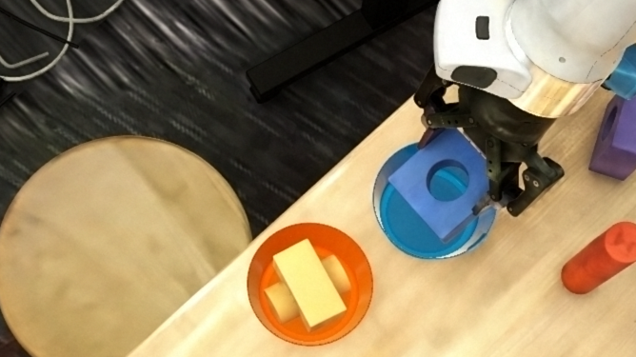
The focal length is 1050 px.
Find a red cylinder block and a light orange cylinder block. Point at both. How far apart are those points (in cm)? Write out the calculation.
Red cylinder block: at (604, 250), depth: about 89.7 cm
Light orange cylinder block: at (279, 303), depth: about 99.3 cm
Difference in the image plane: about 28.1 cm
Depth difference = 99.3 - 89.7 = 9.6 cm
Straight-line distance = sqrt(difference in the image plane^2 + depth difference^2) = sqrt(28.1^2 + 9.6^2) = 29.7 cm
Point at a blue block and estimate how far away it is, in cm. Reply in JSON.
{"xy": [447, 215], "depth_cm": 94.7}
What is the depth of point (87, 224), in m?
1.369
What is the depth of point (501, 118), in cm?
81.4
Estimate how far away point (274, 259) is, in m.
0.982
